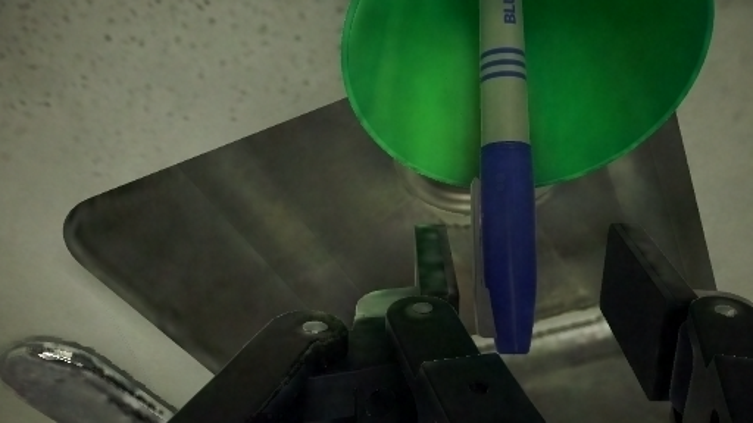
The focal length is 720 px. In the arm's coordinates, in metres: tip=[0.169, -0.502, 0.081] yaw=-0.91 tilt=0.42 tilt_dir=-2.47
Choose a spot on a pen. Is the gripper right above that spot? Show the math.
Pen: at (503, 124)
Spot straight below the gripper: (515, 224)
Error right in the image ≈ -0.003 m
Error up in the image ≈ 0.022 m
Image right, in the arm's axes = (cos(yaw), sin(yaw)) = (cos(-0.91), sin(-0.91)) = (0.614, -0.790)
Image up, in the arm's axes = (-sin(yaw), cos(yaw)) = (0.790, 0.614)
Move = error right × image right + error up × image up = -0.003 × (0.614, -0.790) + 0.022 × (0.790, 0.614) = (0.016, 0.016) m
New position = tip + move = (0.169, -0.502) + (0.016, 0.016) = (0.185, -0.486) m
Distance to move = √(0.016² + 0.016²) = 0.023 m
Lined up (within 0.02 m)? 0.023 ≥ 0.02, so no
